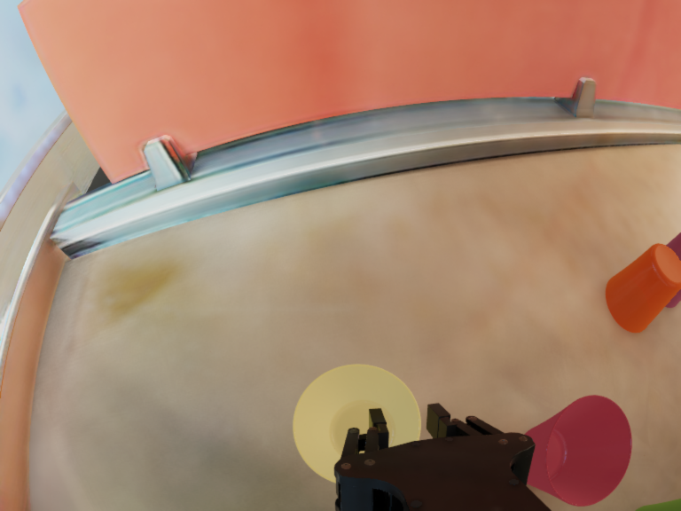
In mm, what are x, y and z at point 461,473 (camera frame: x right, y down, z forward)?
(45, 81, 91)

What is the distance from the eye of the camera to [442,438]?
0.398 feet

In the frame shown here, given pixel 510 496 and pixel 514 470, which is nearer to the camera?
pixel 510 496

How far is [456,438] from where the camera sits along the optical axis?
0.392 feet

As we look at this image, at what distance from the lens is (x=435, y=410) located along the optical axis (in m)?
0.163

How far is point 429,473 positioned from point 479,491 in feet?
0.071

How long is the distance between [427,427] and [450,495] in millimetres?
96

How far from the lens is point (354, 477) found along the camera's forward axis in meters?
0.096

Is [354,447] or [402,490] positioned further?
[354,447]

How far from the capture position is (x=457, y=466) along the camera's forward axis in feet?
0.316

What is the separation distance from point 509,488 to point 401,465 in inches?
1.71

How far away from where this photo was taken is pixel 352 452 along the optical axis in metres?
0.122

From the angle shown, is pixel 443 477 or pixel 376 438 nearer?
pixel 443 477

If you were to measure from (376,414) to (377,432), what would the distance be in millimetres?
20

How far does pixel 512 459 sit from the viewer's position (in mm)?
94

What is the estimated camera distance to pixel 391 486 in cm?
9.0

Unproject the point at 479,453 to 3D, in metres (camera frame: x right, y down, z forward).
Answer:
(0.057, 0.082, 0.103)
